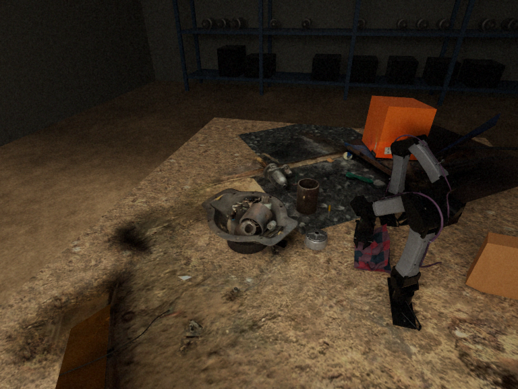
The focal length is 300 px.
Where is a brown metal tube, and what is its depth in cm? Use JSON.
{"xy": [308, 208], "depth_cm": 154.9}
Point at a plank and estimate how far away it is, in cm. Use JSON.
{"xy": [89, 340], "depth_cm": 99.0}
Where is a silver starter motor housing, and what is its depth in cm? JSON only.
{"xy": [281, 173], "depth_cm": 177.5}
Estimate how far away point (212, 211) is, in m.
1.353
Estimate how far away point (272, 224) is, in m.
1.286
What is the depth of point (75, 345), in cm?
97.5
